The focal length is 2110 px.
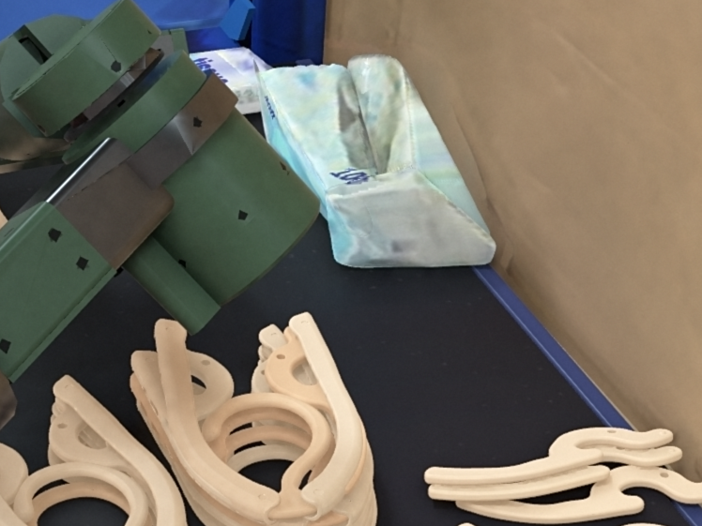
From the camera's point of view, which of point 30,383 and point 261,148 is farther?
point 30,383

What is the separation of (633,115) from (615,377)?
0.125 metres

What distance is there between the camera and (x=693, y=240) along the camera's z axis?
0.871m

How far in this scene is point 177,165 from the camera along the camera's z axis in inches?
26.55

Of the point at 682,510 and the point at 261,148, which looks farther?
the point at 682,510

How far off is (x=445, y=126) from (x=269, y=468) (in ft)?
0.859

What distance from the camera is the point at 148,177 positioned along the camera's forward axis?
0.675 m

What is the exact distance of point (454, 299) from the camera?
3.241 ft

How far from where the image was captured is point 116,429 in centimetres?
85.0

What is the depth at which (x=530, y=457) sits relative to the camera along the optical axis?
88.7cm

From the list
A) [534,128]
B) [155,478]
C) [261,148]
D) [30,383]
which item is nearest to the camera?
[261,148]

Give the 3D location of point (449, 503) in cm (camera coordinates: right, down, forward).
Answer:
(4.0, 9.8, 85.7)

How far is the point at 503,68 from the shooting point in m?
0.995

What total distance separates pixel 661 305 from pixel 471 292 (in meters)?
0.121

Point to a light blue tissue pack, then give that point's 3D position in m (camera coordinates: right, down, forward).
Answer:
[389,157], at (0.018, -0.051, 1.007)

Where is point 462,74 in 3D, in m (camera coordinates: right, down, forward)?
(0.055, -0.093, 1.038)

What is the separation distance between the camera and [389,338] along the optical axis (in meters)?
0.957

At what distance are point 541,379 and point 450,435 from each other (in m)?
0.062
